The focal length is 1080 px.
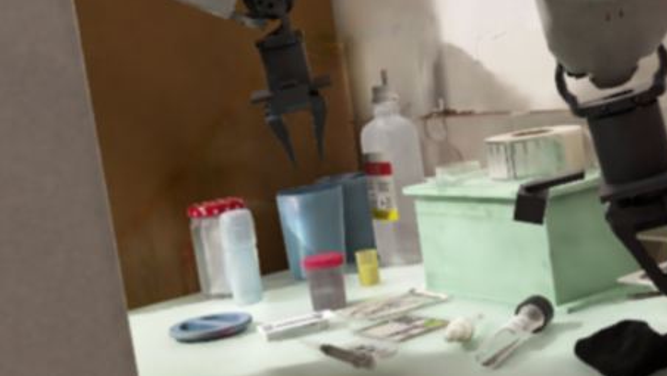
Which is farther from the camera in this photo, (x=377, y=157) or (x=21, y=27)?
(x=377, y=157)

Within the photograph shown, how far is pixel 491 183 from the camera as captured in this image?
114.8 cm

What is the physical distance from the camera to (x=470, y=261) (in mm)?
1160

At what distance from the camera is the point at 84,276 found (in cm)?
55.8

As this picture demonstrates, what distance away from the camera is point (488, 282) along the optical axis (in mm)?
1141

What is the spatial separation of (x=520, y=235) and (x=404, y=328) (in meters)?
0.15

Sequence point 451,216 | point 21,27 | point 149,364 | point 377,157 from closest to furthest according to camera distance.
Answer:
point 21,27, point 149,364, point 451,216, point 377,157

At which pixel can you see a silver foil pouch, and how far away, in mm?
[361, 310], 1172 mm

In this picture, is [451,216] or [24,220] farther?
[451,216]

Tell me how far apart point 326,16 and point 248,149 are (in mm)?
234

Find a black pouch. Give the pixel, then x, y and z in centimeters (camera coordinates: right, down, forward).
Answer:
(644, 354), at (23.8, 12.7, 82.8)

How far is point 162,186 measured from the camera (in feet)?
4.77

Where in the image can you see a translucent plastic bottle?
[396,137]

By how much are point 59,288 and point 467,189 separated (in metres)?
0.64

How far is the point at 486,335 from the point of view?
1015mm

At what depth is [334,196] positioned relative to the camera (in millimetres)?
1402

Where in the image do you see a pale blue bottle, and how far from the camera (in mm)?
[240, 282], 1304 mm

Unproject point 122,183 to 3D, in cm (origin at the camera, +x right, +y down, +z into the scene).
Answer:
(-27.8, -0.6, 142.6)

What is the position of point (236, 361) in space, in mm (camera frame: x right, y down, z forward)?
(-95, 170, 1056)

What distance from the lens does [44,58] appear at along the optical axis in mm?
546

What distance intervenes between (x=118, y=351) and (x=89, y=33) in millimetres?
903
